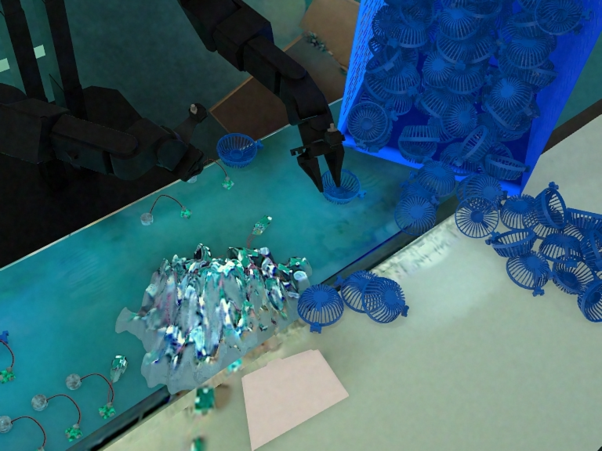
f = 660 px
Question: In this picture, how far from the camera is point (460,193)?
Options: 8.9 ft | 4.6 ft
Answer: 4.6 ft

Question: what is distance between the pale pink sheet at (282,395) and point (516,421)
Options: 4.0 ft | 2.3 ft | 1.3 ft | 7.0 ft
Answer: 1.3 ft

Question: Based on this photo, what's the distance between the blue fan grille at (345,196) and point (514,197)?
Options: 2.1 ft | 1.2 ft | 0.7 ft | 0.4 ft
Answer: 1.2 ft

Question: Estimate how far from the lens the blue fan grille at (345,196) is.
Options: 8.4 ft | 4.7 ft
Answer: 4.7 ft

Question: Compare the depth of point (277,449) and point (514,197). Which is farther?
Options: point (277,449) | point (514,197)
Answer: point (514,197)

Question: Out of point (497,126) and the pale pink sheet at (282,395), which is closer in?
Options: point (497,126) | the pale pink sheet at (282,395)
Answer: the pale pink sheet at (282,395)

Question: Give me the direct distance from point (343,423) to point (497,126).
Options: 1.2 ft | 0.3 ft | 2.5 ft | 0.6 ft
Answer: 2.5 ft

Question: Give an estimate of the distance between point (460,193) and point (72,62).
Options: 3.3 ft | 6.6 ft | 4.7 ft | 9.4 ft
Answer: 3.3 ft

